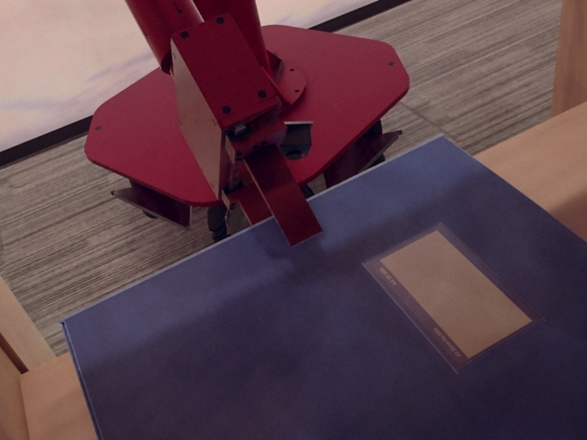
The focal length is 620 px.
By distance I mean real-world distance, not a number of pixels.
range the point at x=387, y=422 to the point at x=410, y=279: 9.8 centimeters
depth to the point at x=410, y=279: 39.4 centimeters
the point at x=387, y=422 observed depth: 33.1 centimeters
the point at x=182, y=401 distance from viewpoint: 35.4 centimeters
depth to the point at x=569, y=422: 32.0 centimeters
camera depth of the point at x=123, y=103: 126.8 centimeters
the point at x=244, y=351 depth estimate: 37.3 centimeters
the point at x=275, y=280 z-depth: 40.8 centimeters
